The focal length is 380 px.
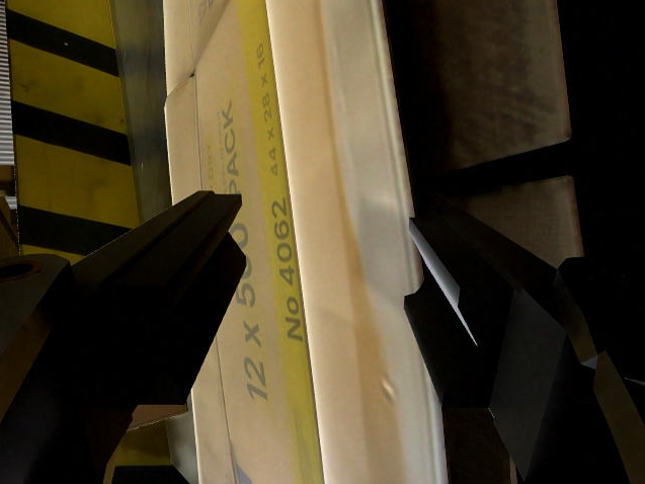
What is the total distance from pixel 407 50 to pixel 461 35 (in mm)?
26

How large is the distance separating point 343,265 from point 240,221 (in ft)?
0.601

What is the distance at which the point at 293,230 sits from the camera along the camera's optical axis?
0.737ft

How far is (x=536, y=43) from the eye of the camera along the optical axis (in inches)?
4.34

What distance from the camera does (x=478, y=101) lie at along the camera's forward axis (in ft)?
0.414

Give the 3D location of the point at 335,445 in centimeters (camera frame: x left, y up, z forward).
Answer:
(-0.5, -7.8, 14.5)

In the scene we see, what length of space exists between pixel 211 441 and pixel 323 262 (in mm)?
322

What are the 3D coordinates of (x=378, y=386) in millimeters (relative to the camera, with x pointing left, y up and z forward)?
(-15, -40, 104)

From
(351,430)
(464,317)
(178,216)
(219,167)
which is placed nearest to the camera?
(464,317)

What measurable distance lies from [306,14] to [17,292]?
0.116m

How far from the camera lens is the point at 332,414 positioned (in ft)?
0.476

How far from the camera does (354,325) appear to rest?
114mm

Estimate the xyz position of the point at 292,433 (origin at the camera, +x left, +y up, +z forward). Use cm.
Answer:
(2.0, -12.7, 24.9)

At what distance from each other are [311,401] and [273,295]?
0.231 ft

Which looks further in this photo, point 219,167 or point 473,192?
point 219,167

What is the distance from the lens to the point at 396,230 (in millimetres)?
88

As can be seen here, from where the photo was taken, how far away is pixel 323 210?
128 millimetres

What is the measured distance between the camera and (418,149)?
0.493 ft

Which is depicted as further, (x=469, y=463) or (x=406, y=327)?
(x=469, y=463)

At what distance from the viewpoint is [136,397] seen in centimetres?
6.0

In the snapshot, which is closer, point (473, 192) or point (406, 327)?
point (406, 327)

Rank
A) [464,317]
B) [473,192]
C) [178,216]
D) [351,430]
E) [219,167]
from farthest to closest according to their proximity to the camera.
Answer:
[219,167] > [473,192] > [351,430] > [178,216] > [464,317]

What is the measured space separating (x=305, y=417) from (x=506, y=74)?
210mm
